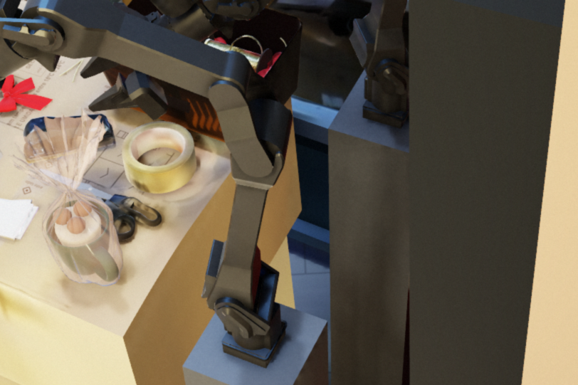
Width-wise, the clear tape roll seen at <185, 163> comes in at 0.10 m.
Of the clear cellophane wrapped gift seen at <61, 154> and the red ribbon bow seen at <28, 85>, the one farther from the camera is the red ribbon bow.
